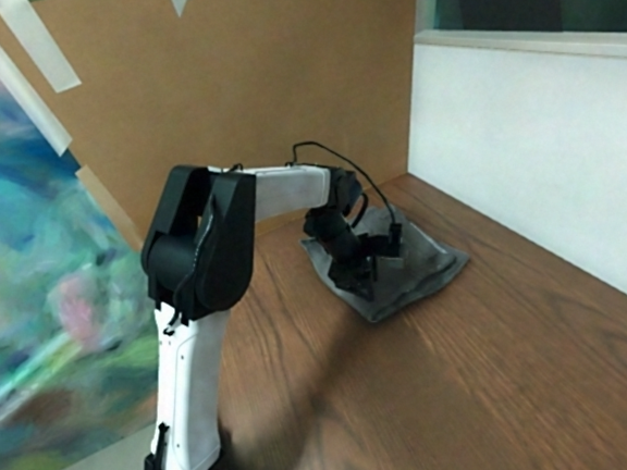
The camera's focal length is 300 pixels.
1. Can you estimate how far the point at x=554, y=449 is from the point at x=505, y=286? I need it in centimeters. Just the number.
27.7
2. Compute the depth of the point at x=395, y=237 in camera coordinates. I need it in centimeters. Just the number.
52.5
3. How far off is the point at x=425, y=397 from whoever took this picture? I need it in centimeters. Just the number.
50.1
4. For this image, determine the depth of the point at x=314, y=435. I need it in centimeters. Just the number.
47.5
5. distance from camera to the point at x=554, y=449? I need it in centimeters. Just the number.
43.9
6. Say whether the point at x=505, y=286 sits closer to the lens than the point at x=479, y=372 does. Answer yes or no.
no
7. camera to the point at x=61, y=103 distance pls
I need it in centimeters. Just the number.
50.6
